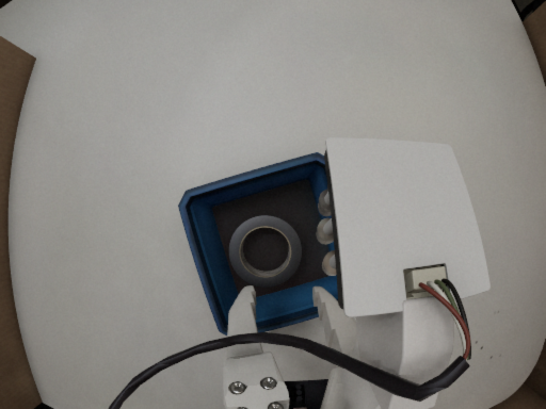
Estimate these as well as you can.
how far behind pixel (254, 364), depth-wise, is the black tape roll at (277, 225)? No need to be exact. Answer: about 0.13 metres
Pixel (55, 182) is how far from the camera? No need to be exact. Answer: about 0.23 metres
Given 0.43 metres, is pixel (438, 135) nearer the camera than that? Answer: yes
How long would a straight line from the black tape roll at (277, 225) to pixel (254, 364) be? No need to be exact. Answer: about 0.14 metres
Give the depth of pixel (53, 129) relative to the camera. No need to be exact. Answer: about 0.24 metres
